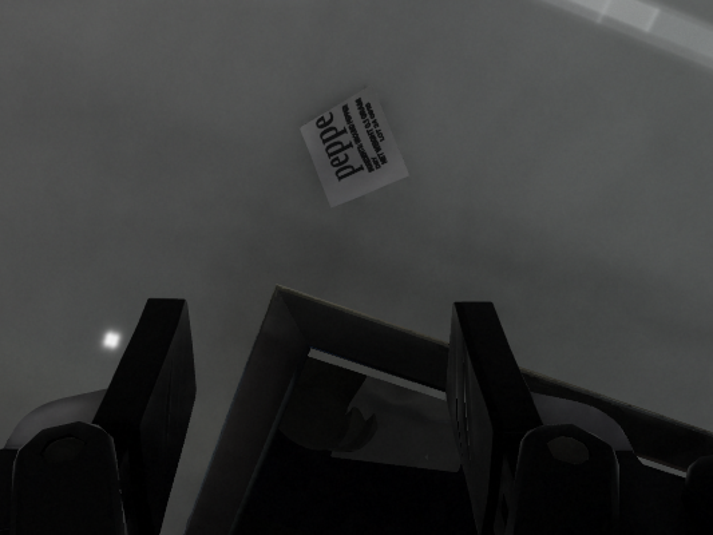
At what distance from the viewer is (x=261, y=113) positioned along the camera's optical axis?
217 mm

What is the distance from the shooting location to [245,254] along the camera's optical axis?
0.776ft

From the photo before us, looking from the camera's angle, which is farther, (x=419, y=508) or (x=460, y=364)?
(x=419, y=508)

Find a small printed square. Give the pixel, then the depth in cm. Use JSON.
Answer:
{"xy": [356, 147], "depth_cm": 21.8}

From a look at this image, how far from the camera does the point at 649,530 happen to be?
0.088 metres

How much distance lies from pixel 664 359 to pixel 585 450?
17.6 cm

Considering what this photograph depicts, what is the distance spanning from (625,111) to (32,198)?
0.592ft

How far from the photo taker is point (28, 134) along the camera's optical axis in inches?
8.68

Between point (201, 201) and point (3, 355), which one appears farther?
point (3, 355)

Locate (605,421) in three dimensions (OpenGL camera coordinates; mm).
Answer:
(35, -22, -107)

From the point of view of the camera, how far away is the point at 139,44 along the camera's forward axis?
0.209 m

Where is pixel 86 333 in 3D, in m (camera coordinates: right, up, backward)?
(-0.092, -0.022, -0.250)

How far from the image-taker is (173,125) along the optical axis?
0.219 m

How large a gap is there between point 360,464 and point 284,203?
1.294 ft

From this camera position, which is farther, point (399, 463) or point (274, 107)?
point (399, 463)

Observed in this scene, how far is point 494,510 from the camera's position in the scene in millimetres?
107

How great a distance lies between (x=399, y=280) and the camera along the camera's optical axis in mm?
240
